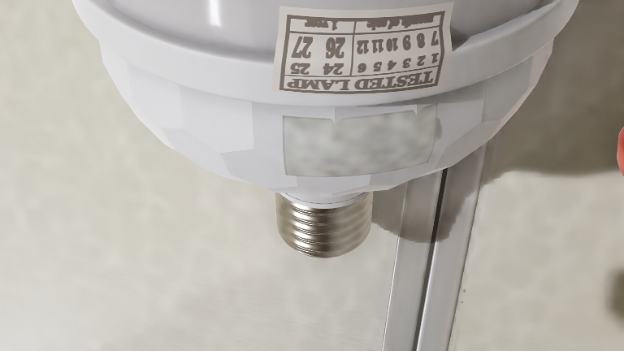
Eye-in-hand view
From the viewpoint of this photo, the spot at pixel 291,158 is twelve centimetres away.
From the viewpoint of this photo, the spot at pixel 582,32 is nineteen centimetres away.
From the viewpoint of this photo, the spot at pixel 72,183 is twenty-five centimetres away.
